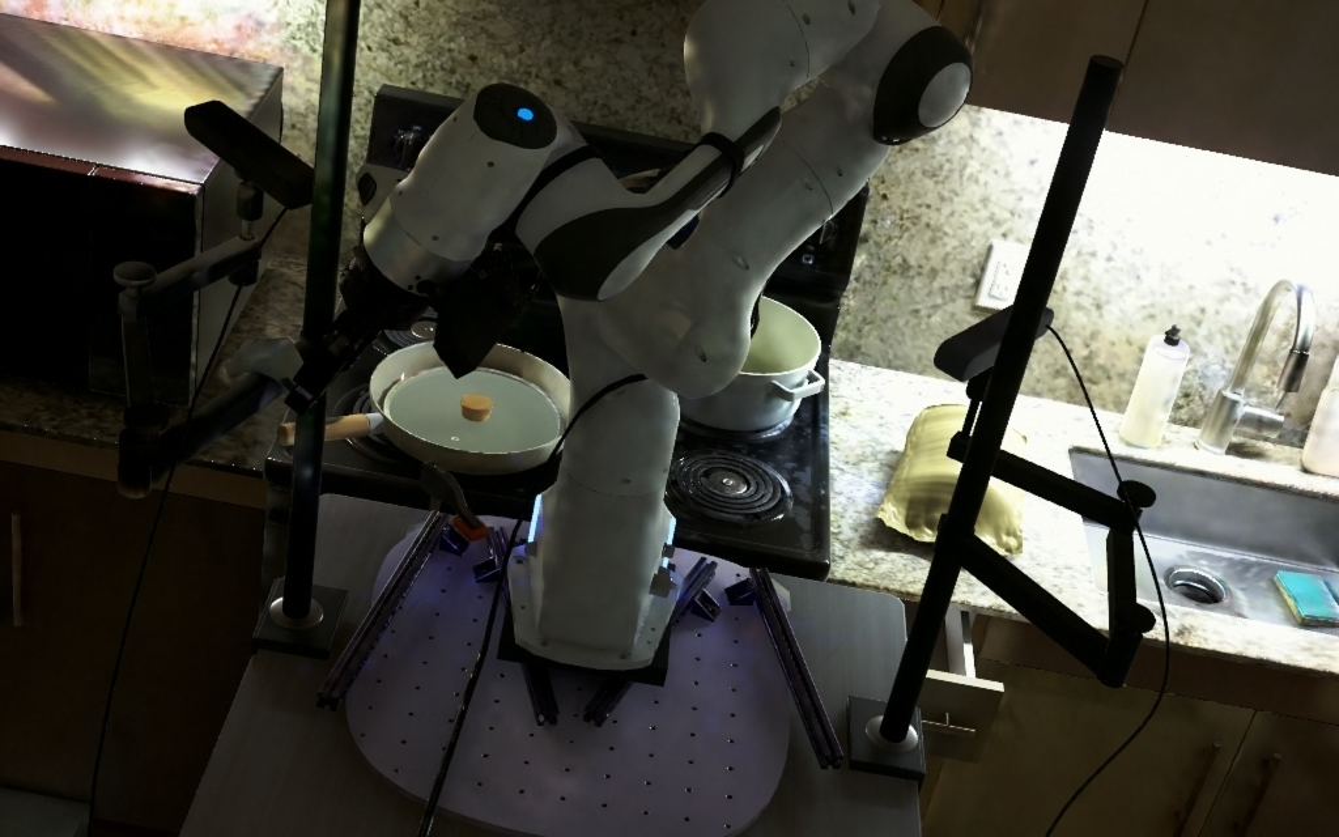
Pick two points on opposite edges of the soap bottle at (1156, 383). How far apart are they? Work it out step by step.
Physical size ≈ 21.4 cm
Edges: (1136, 447), (1176, 325)
Size in pixels = √((1176 - 1136)² + (447 - 325)²) = 128 px
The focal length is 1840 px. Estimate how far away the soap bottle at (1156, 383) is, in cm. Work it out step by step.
Distance from the camera = focal length × physical size / size in pixels = 1840 × 21.4 / 128 = 307.6 cm
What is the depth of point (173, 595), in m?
2.651
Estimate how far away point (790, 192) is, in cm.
175.2
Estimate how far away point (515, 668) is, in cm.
186.9
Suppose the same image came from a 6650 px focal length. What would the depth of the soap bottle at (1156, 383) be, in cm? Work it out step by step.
Distance from the camera = focal length × physical size / size in pixels = 6650 × 21.4 / 128 = 1111.8 cm
